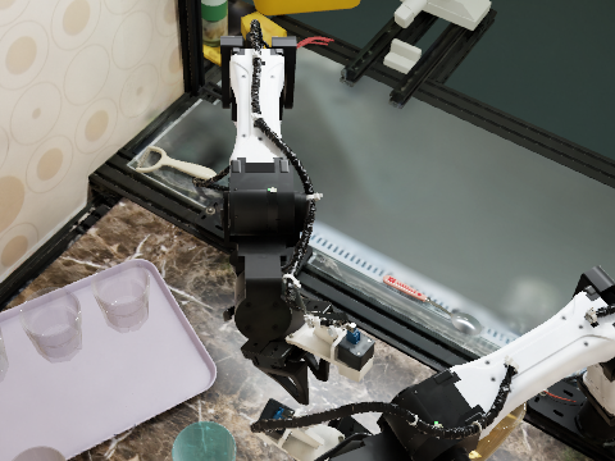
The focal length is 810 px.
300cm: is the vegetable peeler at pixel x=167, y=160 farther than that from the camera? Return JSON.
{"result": false}
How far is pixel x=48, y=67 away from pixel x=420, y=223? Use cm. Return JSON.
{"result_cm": 66}
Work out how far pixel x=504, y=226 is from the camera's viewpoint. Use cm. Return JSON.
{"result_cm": 143}
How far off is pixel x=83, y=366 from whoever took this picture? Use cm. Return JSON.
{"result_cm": 120}
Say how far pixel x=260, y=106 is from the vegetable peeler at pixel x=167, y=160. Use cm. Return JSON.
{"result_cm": 58}
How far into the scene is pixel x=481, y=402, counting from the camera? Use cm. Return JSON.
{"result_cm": 74}
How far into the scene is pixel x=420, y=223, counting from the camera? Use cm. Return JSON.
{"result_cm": 142}
